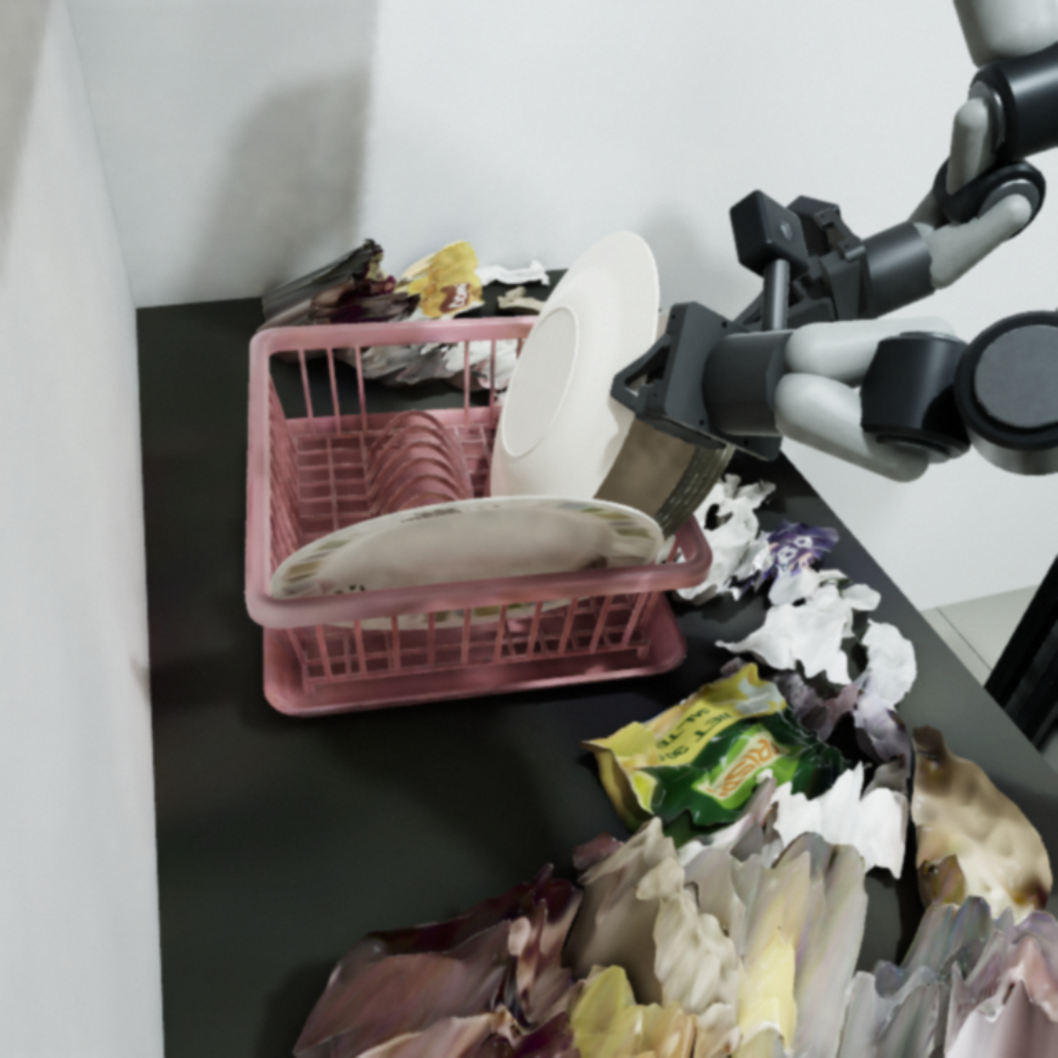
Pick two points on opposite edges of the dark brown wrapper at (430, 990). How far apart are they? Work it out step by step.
Real size ~ 14.7 cm
Edge pixels: (296, 1043), (564, 938)
Size in the image = sqrt((564 - 296)**2 + (1043 - 938)**2) = 288 px
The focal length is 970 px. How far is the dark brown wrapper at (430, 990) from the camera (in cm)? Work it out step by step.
Distance = focal length * real size / size in the image = 970 * 14.7 / 288 = 49.5 cm
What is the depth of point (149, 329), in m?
1.066
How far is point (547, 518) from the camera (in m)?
0.602
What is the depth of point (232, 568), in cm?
79.0
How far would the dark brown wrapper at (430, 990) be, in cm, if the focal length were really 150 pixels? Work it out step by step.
Distance = focal length * real size / size in the image = 150 * 14.7 / 288 = 7.7 cm
